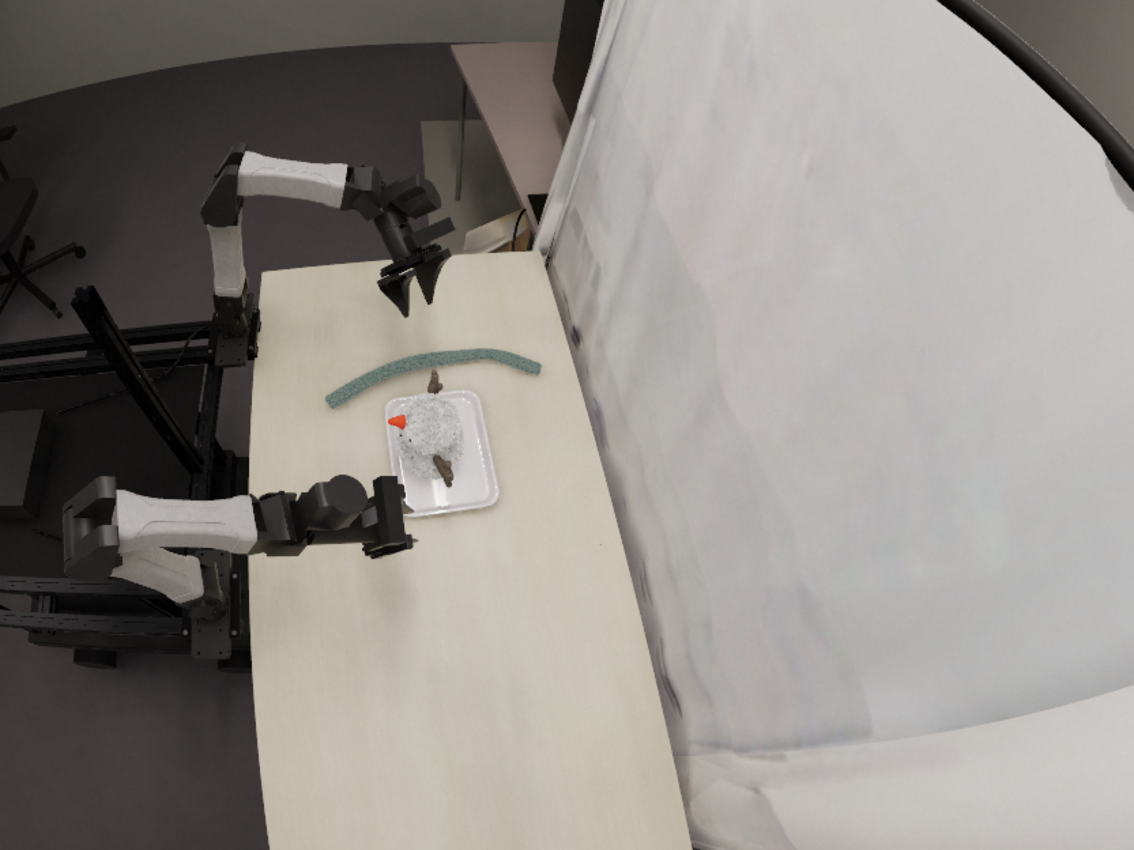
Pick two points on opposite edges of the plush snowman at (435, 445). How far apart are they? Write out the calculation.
True size ≈ 15.3 cm
Edges: (410, 401), (453, 477)
Size in the image = sqrt((453 - 410)^2 + (477 - 401)^2) = 87 px
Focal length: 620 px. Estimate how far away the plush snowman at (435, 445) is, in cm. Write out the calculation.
Depth = focal length * true size / size in the image = 620 * 15.3 / 87 = 109.0 cm
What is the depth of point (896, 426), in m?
0.492
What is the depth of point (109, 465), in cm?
113.5
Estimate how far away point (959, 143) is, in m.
0.354
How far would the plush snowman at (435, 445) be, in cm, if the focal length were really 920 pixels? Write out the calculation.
Depth = focal length * true size / size in the image = 920 * 15.3 / 87 = 161.8 cm
